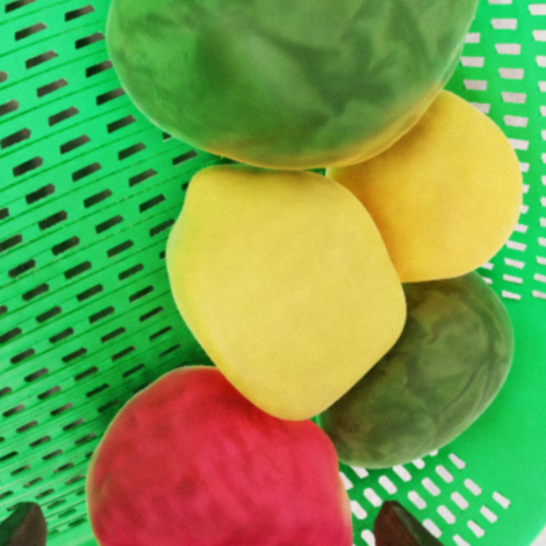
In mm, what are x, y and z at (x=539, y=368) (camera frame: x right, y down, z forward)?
(103, 38, 141)

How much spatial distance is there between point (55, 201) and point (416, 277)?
88mm

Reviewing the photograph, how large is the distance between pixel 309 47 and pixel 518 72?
0.201m

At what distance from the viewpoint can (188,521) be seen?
0.079 metres

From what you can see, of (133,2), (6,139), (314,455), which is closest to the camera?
(133,2)

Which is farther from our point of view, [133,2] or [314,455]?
[314,455]

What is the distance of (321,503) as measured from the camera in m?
0.090

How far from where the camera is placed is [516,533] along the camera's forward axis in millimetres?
117

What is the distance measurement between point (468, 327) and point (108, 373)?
0.102m

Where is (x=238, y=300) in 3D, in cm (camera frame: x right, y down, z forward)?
(-0.6, 0.5, 7.9)

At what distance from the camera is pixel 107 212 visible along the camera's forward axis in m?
0.094

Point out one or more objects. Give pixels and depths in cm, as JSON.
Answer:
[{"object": "yellow lemon", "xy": [308, 336], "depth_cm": 8.8}, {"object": "red pomegranate", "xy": [268, 525], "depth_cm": 8.1}, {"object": "green plastic basket", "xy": [522, 439], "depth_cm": 13.9}]

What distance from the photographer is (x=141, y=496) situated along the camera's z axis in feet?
0.270

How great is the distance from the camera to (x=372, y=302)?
3.74 inches

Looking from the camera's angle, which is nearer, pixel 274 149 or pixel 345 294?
pixel 274 149

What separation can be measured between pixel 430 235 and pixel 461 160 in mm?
18

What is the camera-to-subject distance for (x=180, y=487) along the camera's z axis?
3.26 inches

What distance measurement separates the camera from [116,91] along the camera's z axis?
0.090 m
